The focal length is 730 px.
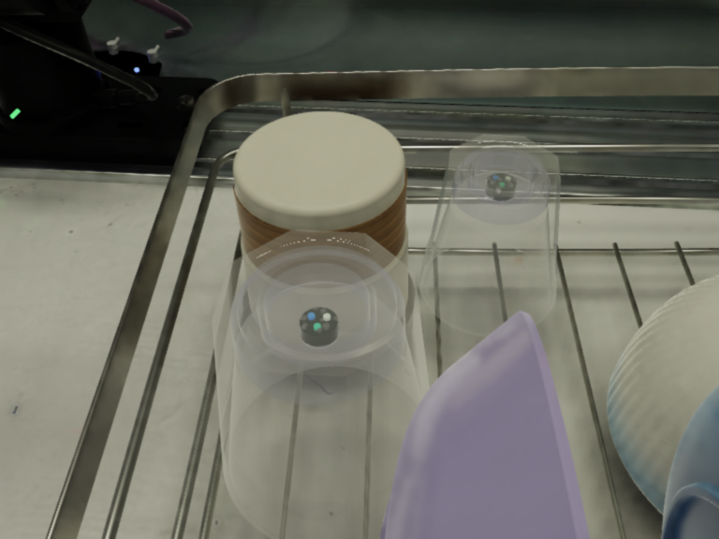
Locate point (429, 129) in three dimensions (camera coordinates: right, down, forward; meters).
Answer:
(0.044, -0.089, 0.465)

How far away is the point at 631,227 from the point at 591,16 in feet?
0.774

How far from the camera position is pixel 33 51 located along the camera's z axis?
40.8cm

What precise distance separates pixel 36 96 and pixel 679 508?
0.400 meters

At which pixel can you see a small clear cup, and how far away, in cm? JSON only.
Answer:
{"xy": [474, 287], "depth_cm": 30.2}

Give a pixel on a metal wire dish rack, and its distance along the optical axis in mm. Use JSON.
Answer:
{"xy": [91, 458], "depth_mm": 193}

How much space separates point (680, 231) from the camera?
400 mm

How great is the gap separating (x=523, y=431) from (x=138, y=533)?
0.240 meters

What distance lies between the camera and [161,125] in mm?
445

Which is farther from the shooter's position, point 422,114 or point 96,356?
point 422,114

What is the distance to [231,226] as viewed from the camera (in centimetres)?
41.4

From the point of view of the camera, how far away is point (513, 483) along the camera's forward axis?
0.084 metres

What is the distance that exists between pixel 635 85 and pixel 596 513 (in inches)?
6.96

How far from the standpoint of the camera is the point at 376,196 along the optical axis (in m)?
0.263

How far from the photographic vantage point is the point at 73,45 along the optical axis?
0.423 metres

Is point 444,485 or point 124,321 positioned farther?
point 124,321

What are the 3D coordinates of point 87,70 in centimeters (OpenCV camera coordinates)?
(-16.3, -11.9, 43.9)

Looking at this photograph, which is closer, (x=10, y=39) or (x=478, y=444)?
(x=478, y=444)

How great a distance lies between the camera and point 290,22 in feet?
1.873
